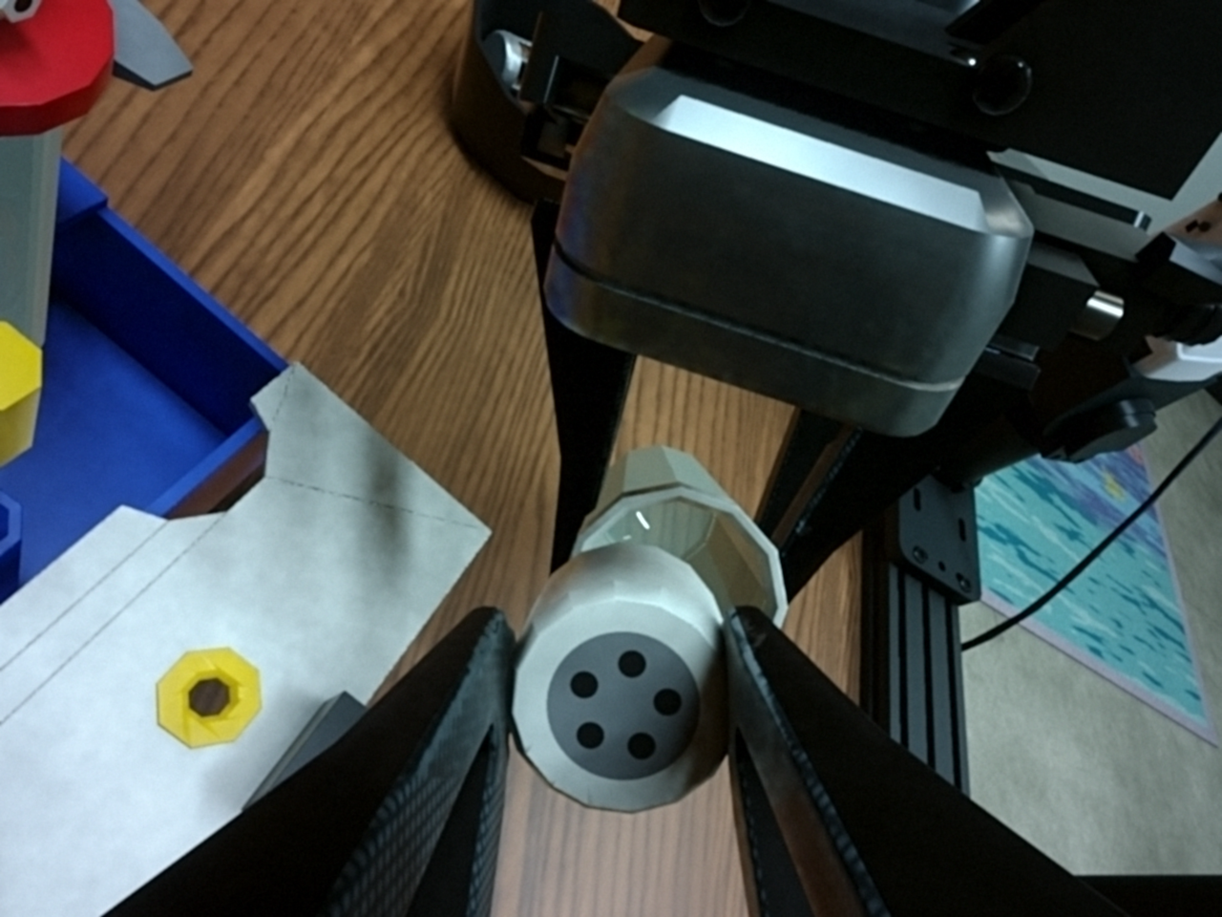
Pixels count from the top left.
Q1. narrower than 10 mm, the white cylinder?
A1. No.

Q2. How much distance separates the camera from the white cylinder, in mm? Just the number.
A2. 97

